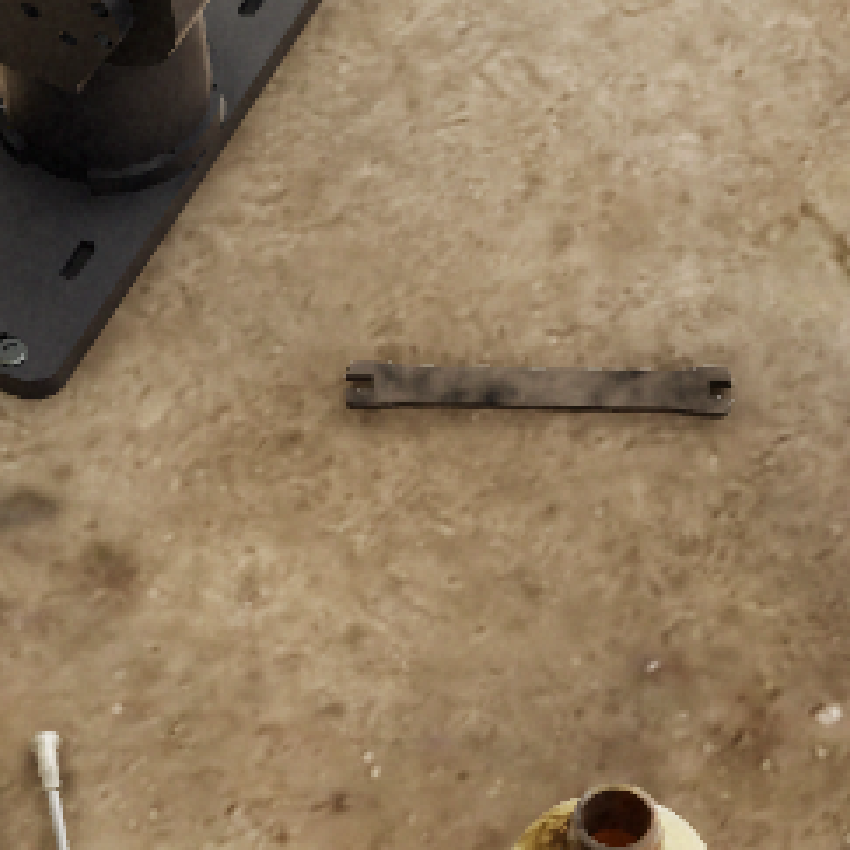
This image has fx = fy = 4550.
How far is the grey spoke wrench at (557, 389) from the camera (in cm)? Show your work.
Actual span: about 10.0 cm
Edges: (371, 386), (709, 393)
Apparent span = sqrt((709 - 371)^2 + (393 - 386)^2) = 338 px
Depth = focal length * actual span / apparent span = 4550 * 10.0 / 338 = 134.6 cm
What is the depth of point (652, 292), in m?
1.379
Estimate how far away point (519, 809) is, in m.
1.273
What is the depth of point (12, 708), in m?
1.279
